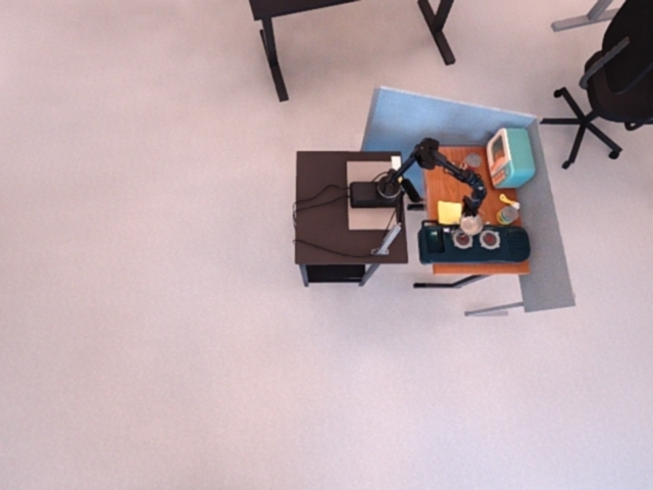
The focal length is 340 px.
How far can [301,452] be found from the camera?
184.1 cm

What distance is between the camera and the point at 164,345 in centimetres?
197.6

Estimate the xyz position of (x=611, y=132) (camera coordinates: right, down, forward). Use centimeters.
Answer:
(206.6, -81.7, 244.0)

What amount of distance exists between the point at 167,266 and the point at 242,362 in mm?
757

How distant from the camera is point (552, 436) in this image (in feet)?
6.198

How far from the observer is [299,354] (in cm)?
197.8

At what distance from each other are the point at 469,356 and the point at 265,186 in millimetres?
1665

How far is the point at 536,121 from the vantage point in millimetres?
1375

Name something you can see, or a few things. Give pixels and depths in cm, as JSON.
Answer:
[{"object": "dark teal toy stove", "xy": [448, 243], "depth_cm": 138.4}, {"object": "teal toy microwave", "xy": [505, 154], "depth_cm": 139.8}, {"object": "silver metal bowl", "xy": [471, 226], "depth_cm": 138.2}, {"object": "yellow cloth", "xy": [449, 210], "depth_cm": 146.2}]

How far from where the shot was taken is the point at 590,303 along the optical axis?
209.7 centimetres

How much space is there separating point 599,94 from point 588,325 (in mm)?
1365

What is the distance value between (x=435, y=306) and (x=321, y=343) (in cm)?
72.9

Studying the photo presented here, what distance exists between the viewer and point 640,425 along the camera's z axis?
1915 mm

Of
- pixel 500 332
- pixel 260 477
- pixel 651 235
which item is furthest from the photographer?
pixel 651 235

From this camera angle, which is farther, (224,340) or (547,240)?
(224,340)

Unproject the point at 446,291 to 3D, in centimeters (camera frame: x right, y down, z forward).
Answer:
(74.7, 28.9, 209.9)

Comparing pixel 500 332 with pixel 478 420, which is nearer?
pixel 478 420

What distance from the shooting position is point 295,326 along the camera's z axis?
2022 mm
